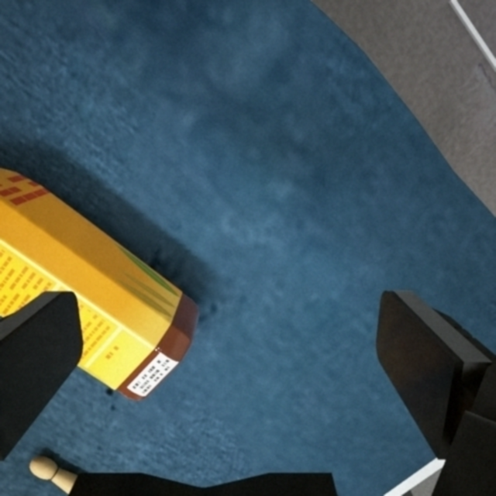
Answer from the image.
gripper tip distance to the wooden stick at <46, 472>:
30.2 cm.
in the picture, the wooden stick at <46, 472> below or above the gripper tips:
Below.
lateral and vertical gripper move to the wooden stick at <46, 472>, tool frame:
Left by 16.2 cm, down by 21.3 cm.
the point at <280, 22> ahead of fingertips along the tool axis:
13.3 cm.
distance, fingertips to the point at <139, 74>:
17.1 cm.
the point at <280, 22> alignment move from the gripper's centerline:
Right by 2.3 cm, up by 11.5 cm.
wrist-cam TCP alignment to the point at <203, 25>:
Left by 2.0 cm, up by 11.3 cm.
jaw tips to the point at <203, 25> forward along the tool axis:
13.3 cm.
